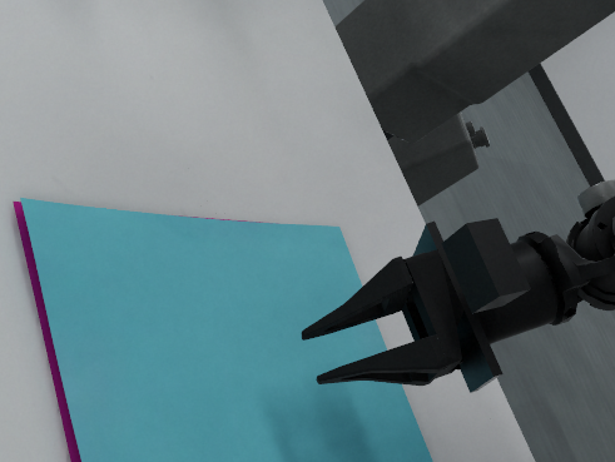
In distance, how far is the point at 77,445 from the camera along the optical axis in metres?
0.370

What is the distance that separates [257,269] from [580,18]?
646 millimetres

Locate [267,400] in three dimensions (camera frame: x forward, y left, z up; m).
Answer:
(0.480, 0.027, -0.114)

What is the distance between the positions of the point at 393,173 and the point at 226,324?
0.351 meters

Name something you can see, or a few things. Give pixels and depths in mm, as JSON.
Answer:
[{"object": "light blue paper sheet", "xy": [194, 332], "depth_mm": 462}]

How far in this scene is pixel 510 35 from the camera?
0.958m

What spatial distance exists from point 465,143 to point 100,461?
39.43 inches

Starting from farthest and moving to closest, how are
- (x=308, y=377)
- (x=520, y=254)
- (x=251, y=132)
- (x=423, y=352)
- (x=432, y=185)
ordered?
(x=432, y=185) > (x=251, y=132) > (x=308, y=377) > (x=520, y=254) > (x=423, y=352)

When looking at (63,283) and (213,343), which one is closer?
(63,283)

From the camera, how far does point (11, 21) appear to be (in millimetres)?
488

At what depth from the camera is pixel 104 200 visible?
1.540 feet

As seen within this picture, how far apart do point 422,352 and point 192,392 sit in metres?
0.141

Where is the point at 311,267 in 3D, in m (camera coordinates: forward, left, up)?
(0.588, -0.003, -0.030)

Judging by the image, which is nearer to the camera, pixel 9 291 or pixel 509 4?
pixel 9 291

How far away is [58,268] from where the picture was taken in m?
0.405

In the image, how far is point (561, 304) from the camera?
1.492ft

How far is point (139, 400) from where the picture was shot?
1.324ft

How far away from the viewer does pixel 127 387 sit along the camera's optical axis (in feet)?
1.318
